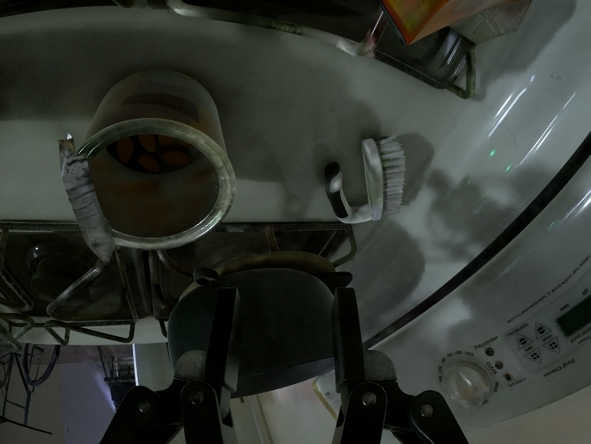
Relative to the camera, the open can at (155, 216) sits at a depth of 16.8 cm.
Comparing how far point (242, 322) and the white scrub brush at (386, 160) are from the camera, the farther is the white scrub brush at (386, 160).
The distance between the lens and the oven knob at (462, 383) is 21.6 cm.
